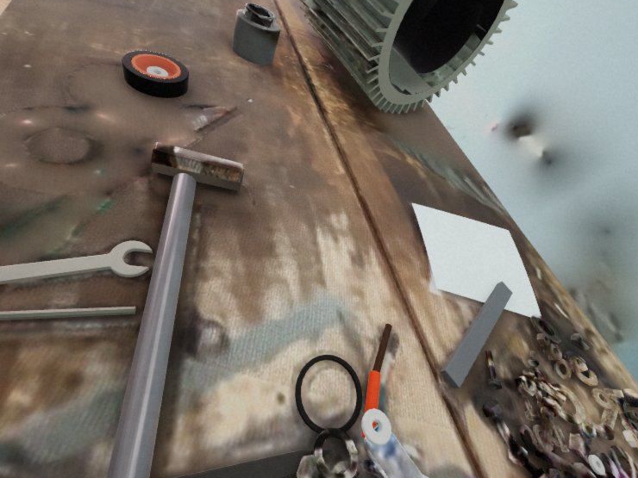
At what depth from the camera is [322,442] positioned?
0.652 feet

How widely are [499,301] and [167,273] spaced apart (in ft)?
1.245

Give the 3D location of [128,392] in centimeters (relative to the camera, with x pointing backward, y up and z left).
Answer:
(-16.7, -9.2, 11.4)

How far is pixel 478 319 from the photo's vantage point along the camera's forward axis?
0.327 m

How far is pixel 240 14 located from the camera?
439 millimetres

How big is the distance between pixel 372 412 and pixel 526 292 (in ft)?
1.092

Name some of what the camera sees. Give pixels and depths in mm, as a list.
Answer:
- grey flat bar [490,312]: 341 mm
- hammer [144,406]: 164 mm
- large light grey spanner [62,270]: 199 mm
- white rectangular sheet [470,261]: 391 mm

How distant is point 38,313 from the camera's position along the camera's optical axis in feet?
0.590

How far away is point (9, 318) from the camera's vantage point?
17.4cm

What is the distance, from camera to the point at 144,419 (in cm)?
16.1

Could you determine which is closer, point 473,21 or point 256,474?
point 256,474

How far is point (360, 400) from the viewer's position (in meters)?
0.231

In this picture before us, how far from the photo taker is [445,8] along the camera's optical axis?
528mm

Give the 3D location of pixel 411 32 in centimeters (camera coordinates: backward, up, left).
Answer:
(-45.3, 33.8, -15.1)

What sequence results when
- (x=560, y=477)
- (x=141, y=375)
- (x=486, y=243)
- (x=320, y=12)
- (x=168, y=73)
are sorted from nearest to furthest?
(x=141, y=375), (x=560, y=477), (x=168, y=73), (x=486, y=243), (x=320, y=12)

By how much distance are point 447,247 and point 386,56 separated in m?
0.327

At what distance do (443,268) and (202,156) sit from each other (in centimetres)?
31.7

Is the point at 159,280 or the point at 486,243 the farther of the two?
the point at 486,243
